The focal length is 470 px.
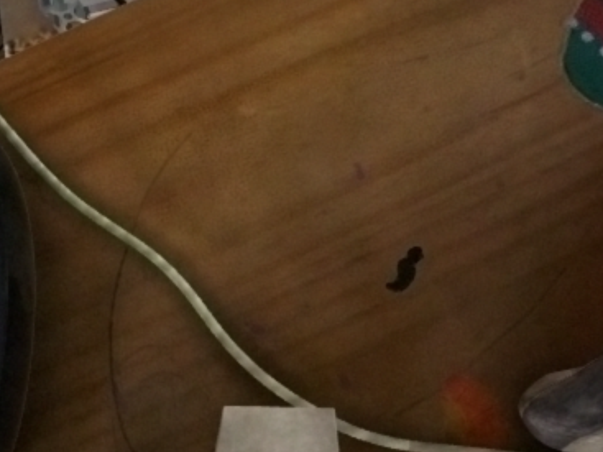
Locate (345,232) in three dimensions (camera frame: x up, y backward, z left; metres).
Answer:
(-0.003, -0.187, -0.018)

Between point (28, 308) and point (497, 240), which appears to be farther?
point (497, 240)

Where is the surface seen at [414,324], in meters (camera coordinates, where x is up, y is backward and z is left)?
(-0.038, -0.177, -0.043)

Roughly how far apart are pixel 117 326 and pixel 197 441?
54 mm

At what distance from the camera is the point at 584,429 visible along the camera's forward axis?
13.3 centimetres

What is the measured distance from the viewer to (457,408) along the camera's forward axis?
16.9cm

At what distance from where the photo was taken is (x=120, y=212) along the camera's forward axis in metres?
0.19

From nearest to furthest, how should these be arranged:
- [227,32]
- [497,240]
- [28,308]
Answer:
[28,308], [497,240], [227,32]

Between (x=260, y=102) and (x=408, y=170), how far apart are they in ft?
0.23

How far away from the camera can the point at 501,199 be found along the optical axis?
18.9 centimetres

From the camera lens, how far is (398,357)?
174 millimetres

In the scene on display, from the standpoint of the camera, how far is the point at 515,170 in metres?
0.19

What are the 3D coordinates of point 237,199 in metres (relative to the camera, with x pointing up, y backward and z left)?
(0.010, -0.192, 0.026)

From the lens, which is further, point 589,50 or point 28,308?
point 589,50

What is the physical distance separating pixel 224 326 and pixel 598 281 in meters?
0.14

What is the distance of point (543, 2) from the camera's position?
0.21m

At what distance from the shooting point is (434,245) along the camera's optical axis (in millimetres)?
185

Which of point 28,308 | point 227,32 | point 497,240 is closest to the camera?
point 28,308

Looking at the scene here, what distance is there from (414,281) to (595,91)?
0.11 metres

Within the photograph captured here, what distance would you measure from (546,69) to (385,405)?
0.15m

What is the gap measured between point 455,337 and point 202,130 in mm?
132

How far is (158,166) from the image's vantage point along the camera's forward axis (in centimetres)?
19.6
